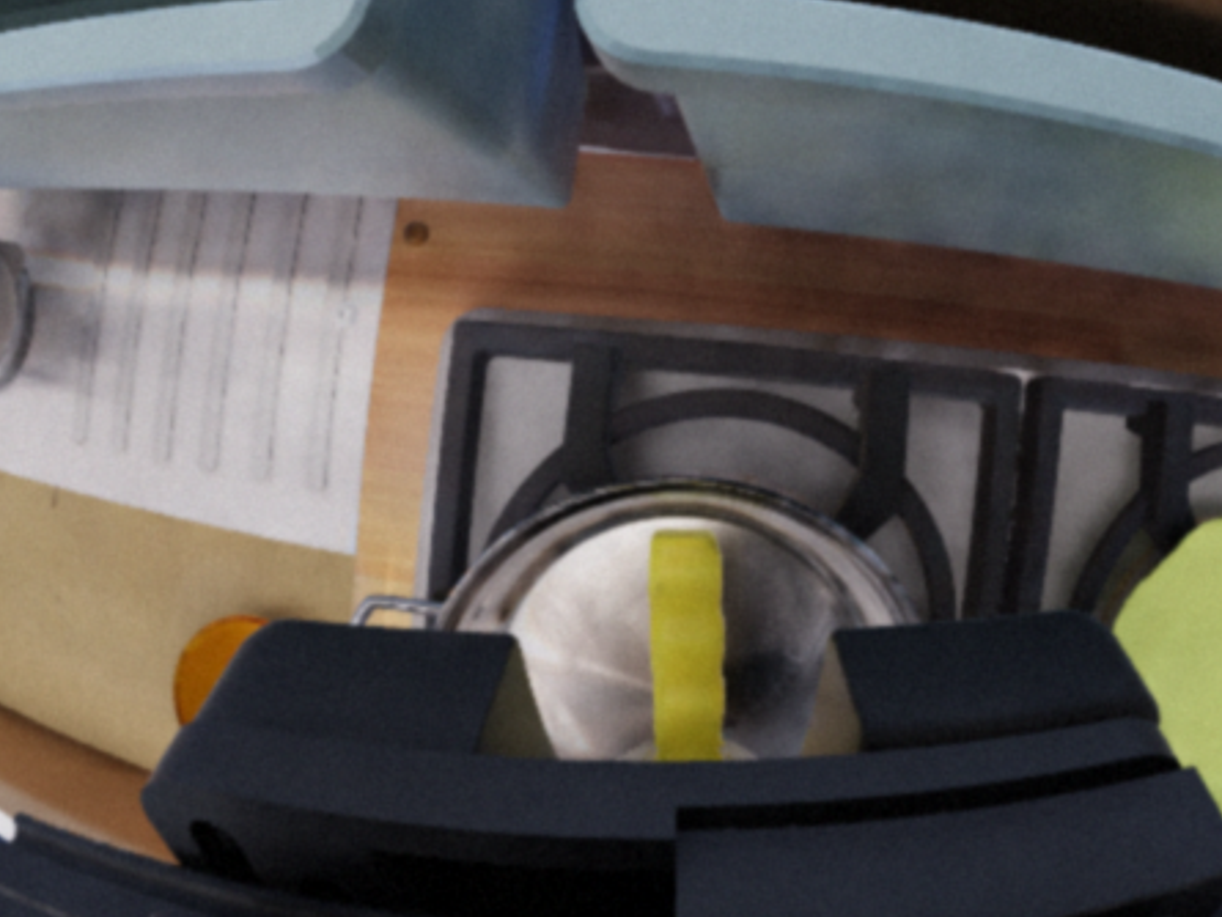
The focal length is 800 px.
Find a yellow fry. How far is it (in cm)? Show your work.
Location: (685, 657)
Endpoints: (651, 645), (724, 642)
Size in the image = √((724 - 651)² + (645 - 642)²) = 73 px
Real size ≈ 1.3 cm
Distance = focal length · real size / size in the image = 800 · 1.3 / 73 = 14.2 cm
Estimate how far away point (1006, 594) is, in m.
0.181
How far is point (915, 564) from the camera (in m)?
0.185
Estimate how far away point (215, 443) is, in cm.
20.2
